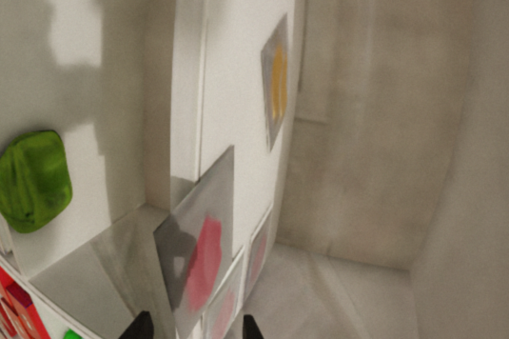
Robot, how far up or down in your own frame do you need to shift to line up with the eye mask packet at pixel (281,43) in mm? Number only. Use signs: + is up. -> 100
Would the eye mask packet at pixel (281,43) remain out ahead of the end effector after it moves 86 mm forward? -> yes
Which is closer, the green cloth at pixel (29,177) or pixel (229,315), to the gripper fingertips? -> pixel (229,315)
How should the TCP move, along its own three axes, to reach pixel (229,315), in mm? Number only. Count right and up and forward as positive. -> 17, -139, 101
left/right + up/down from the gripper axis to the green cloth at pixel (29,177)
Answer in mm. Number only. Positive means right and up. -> -197, -24
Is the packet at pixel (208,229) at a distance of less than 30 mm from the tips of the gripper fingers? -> no
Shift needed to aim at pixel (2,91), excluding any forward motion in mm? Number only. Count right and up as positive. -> -224, 67
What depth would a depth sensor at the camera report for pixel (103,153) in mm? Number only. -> 417
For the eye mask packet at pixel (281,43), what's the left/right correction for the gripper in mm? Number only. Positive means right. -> 60
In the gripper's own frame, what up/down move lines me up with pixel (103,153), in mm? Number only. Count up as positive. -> -60
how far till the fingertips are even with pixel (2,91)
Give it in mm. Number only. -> 178
